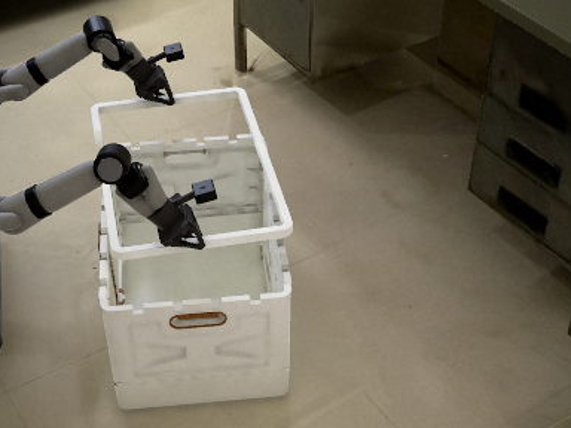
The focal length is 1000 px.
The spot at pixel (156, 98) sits 232 cm from the camera.
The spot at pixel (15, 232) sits 186 cm from the camera.
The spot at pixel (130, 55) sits 220 cm from the camera.
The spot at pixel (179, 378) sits 204 cm from the camera.
